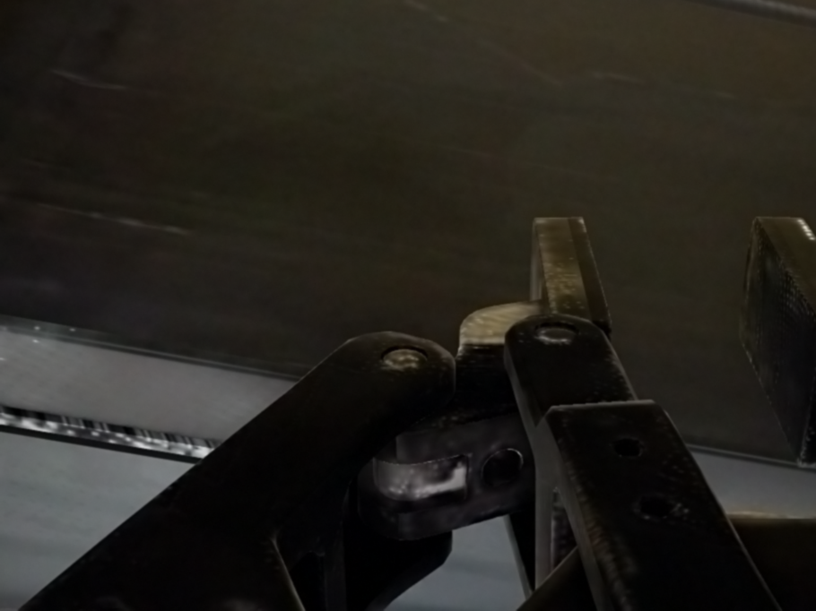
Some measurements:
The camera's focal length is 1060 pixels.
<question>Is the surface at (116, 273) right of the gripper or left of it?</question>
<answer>Left</answer>
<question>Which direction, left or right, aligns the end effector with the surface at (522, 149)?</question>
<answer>Left</answer>
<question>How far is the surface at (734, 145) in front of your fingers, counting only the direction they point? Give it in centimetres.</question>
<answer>12.0 cm</answer>
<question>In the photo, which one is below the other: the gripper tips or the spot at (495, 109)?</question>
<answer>The gripper tips</answer>
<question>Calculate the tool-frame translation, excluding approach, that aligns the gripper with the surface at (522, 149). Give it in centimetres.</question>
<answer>Left 1.7 cm, down 1.2 cm</answer>
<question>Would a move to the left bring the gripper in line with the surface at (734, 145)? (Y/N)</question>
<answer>N</answer>
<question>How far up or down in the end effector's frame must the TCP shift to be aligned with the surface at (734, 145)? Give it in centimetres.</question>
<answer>Down 1.7 cm</answer>
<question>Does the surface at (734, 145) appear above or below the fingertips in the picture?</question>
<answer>Above</answer>
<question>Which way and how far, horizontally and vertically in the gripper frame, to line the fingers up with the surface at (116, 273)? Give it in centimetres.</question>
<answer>Left 9.9 cm, down 1.5 cm</answer>
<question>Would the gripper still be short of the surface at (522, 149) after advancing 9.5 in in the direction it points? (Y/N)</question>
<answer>N</answer>
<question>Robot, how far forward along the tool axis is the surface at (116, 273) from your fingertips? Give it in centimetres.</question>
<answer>3.1 cm</answer>
